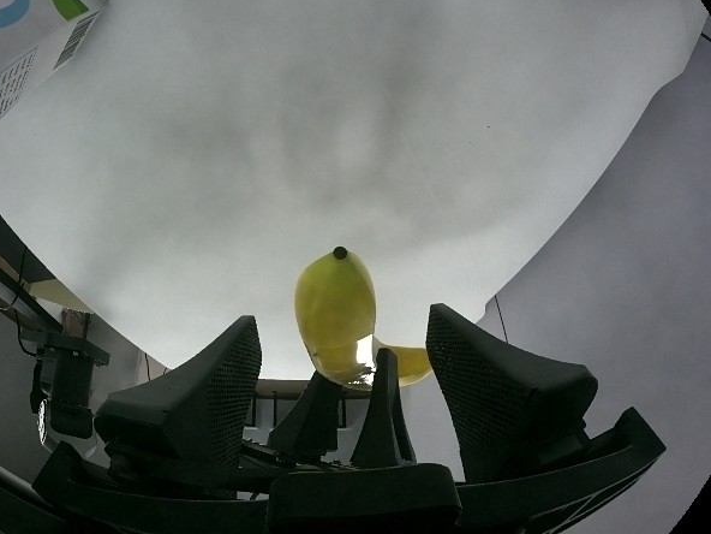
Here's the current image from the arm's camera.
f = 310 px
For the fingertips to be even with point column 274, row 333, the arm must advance twenty-five centimetres.
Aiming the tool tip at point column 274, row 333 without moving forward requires eight centimetres left and nineteen centimetres down.
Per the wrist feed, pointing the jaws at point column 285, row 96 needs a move up.
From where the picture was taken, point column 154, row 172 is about eighteen centimetres away.
